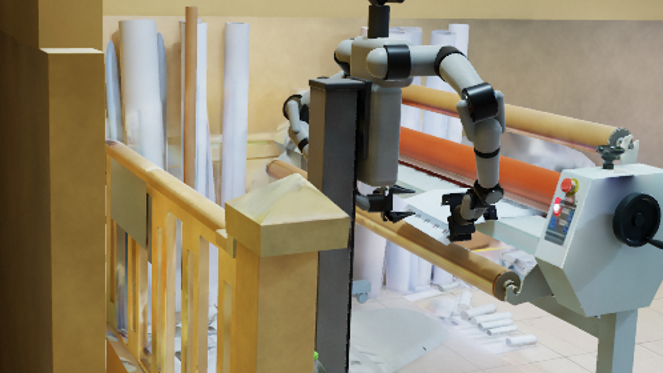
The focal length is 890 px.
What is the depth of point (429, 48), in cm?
237.6
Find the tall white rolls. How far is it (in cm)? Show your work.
Pixel: (144, 92)
Edge pixels: (122, 95), (159, 93)
Apparent size = √((159 - 122)² + (95 - 93)²) = 37 px
Actual size ≈ 15.2 cm
Depth = focal length · actual size / apparent size = 890 · 15.2 / 37 = 365.6 cm
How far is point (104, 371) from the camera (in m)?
1.986
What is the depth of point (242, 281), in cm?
226.6
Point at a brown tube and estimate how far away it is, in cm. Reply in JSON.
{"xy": [192, 92], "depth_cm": 367.7}
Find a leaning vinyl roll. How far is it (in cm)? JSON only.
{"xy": [237, 59], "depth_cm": 388.1}
